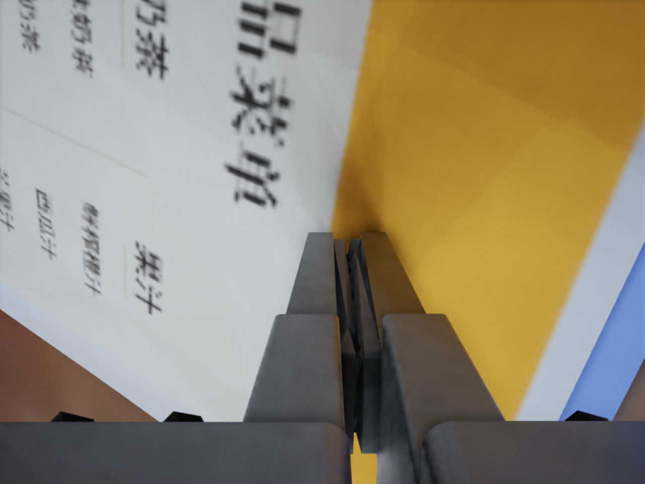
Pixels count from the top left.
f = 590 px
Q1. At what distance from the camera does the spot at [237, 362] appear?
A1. Approx. 5.6 inches.

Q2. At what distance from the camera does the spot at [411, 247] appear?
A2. Approx. 4.2 inches.

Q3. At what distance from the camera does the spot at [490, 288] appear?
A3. Approx. 3.9 inches.

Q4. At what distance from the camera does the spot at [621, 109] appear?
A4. Approx. 3.2 inches.

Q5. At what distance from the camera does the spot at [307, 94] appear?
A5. Approx. 4.2 inches.

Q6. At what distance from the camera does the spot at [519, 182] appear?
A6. Approx. 3.6 inches.

